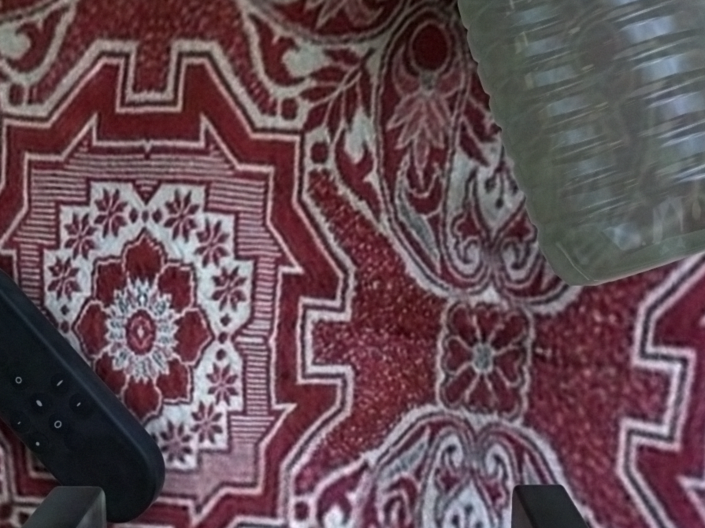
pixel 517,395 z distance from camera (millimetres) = 313
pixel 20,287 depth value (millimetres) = 342
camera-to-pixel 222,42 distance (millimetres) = 328
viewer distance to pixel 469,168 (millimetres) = 312
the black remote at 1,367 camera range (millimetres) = 329
